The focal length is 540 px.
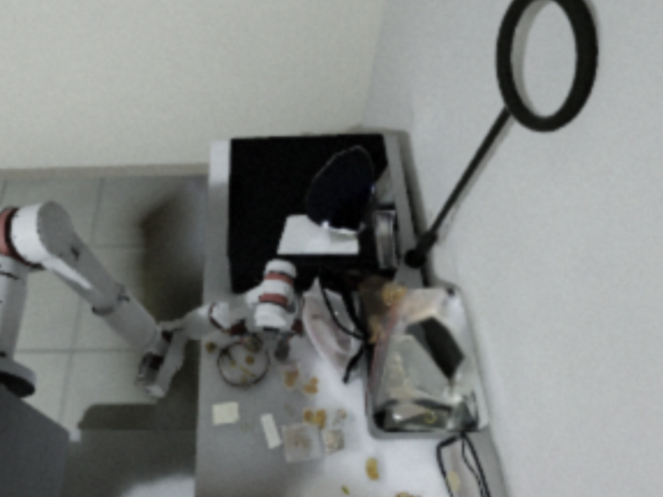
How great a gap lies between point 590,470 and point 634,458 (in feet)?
0.31

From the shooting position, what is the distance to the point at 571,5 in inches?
26.32

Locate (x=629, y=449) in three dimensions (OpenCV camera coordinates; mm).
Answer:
(314, 217, 663)

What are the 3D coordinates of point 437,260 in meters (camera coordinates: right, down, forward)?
(0.229, 0.024, 1.297)

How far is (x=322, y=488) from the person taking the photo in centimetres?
108.7

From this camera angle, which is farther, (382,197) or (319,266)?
(382,197)

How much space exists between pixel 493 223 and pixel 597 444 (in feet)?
1.28

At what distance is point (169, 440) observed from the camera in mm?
1425

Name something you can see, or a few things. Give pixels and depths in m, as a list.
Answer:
- clear bag (398, 373): 1.013 m

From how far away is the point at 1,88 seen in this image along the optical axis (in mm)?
1814

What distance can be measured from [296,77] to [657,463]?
1633mm

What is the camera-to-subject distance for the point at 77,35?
65.69 inches

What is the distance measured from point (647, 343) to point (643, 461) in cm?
12.6

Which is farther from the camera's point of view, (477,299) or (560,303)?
(477,299)

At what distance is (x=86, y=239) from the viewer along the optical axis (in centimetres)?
213.7

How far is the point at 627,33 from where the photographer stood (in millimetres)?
633

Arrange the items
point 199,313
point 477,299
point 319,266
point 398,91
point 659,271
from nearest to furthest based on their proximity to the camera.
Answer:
point 659,271, point 199,313, point 477,299, point 319,266, point 398,91

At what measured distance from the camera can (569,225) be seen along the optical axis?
2.490 ft
